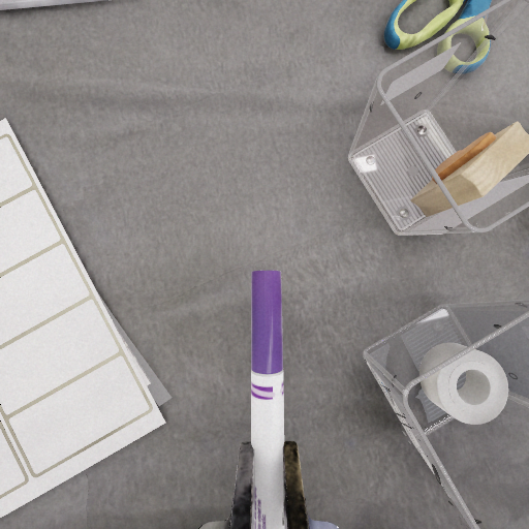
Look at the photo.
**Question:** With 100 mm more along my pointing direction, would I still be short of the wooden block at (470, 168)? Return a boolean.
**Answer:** false

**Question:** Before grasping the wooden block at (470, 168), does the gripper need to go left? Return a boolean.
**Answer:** false

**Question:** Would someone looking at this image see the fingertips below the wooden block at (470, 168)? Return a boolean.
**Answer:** true

